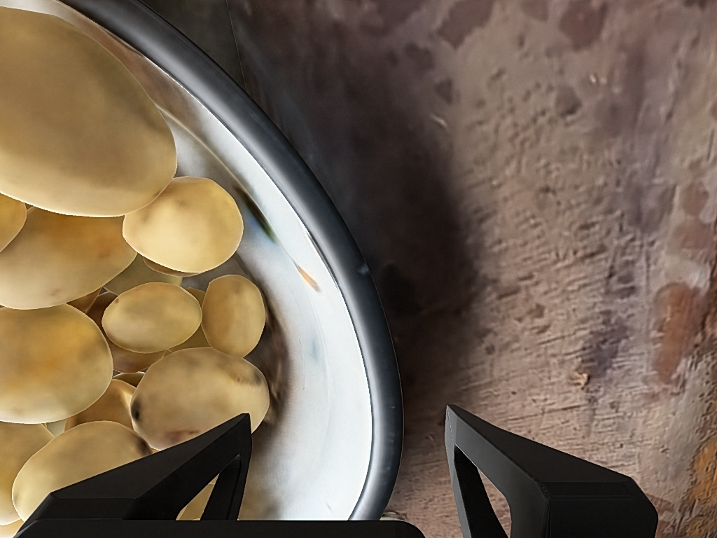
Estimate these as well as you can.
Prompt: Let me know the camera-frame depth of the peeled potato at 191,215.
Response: around 0.219m

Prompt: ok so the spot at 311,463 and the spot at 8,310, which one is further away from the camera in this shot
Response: the spot at 311,463

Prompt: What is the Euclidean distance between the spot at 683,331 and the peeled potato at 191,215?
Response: around 0.254m

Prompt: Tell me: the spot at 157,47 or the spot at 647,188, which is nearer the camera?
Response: the spot at 157,47

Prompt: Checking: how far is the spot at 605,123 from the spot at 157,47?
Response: around 0.192m

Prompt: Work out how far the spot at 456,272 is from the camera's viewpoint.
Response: around 0.263m

